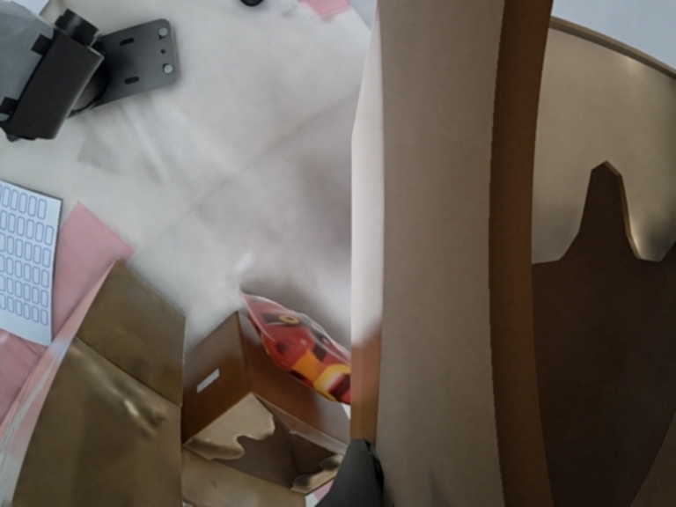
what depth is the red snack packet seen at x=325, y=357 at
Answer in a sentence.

It's about 33 cm away.

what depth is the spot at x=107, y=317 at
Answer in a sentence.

It's about 24 cm away.

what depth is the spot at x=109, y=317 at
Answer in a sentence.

It's about 24 cm away.

